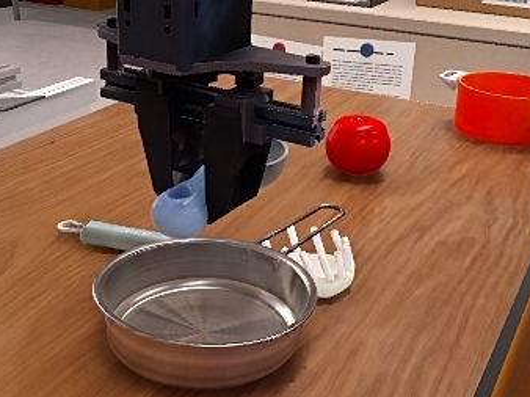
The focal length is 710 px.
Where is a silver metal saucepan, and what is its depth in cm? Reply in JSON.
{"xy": [163, 292], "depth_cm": 35.4}
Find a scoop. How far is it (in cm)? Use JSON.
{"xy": [166, 212], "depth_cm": 27.4}
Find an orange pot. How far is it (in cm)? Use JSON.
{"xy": [508, 110], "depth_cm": 55.5}
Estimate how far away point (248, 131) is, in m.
0.26
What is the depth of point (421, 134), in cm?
59.2
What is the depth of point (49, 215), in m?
0.43
